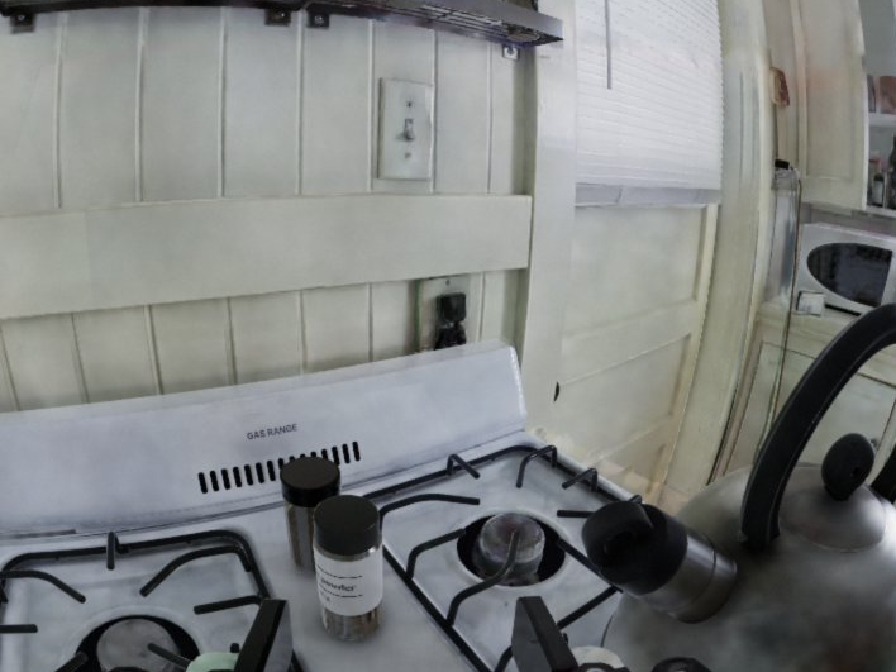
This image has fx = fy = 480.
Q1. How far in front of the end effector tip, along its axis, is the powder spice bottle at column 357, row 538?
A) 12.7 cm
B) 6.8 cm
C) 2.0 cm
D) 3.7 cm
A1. A

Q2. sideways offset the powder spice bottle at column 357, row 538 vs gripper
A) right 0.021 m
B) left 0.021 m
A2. B

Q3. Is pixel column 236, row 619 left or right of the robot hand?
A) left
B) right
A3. A

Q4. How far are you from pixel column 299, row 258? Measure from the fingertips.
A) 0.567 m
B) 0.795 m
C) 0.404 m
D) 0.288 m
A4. C

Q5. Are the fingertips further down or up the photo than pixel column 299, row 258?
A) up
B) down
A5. B

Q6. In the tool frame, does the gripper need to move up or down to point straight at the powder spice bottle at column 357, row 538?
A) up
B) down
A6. B

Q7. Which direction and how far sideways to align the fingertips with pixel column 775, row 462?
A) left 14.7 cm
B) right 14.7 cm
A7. B

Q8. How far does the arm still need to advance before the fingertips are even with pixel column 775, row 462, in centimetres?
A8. 1.1 cm

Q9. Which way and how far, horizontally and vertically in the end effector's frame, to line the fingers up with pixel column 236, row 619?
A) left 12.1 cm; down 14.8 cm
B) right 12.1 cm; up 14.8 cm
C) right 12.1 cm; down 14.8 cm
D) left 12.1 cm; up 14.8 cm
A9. A

